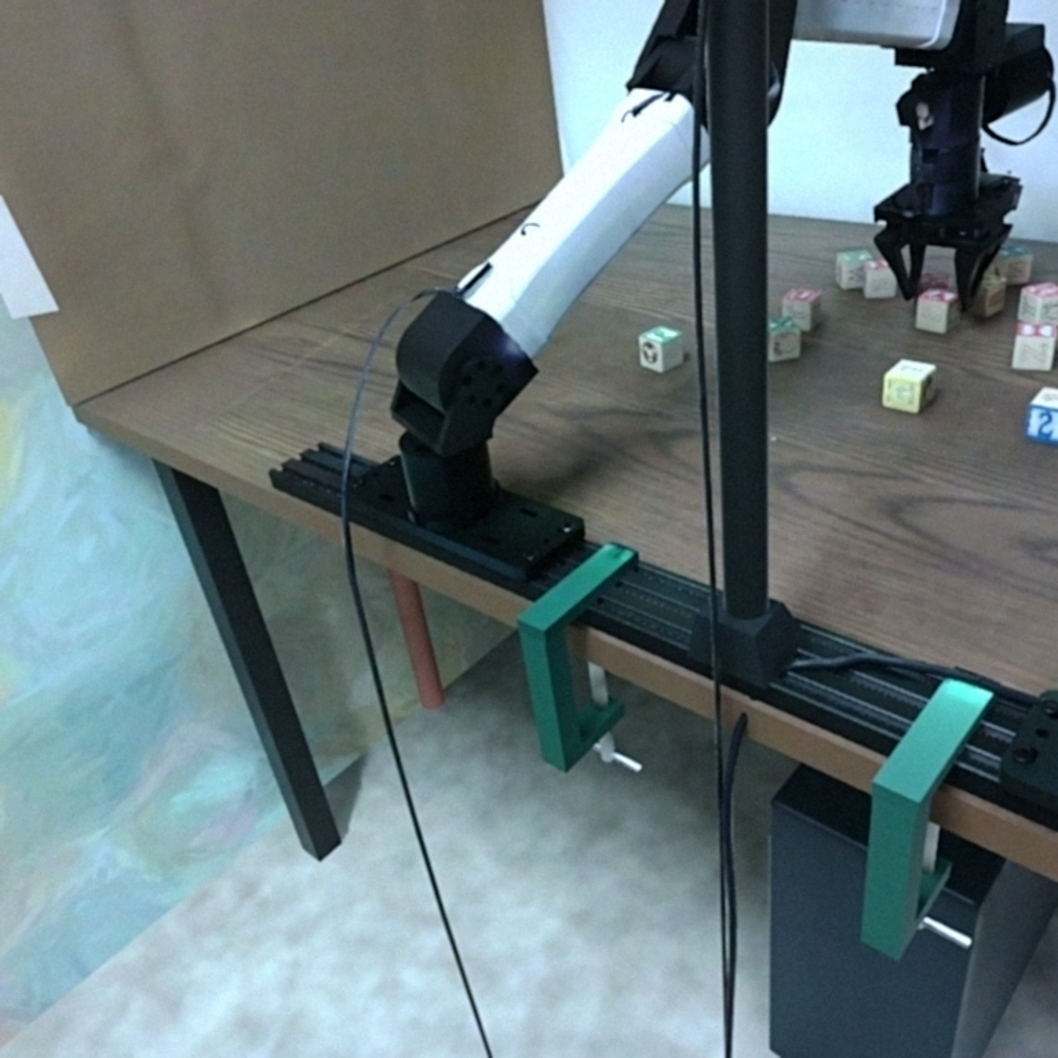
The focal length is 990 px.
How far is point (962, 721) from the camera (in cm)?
50.0
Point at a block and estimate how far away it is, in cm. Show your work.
Pixel: (914, 379)
Opposite edges: (884, 381), (933, 390)
Apparent size = √((933 - 884)² + (390 - 381)²) = 50 px
Real size ≈ 4.3 cm
Depth = focal length · real size / apparent size = 990 · 4.3 / 50 = 85.1 cm
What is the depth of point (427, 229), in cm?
134.9
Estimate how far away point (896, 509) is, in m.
0.710
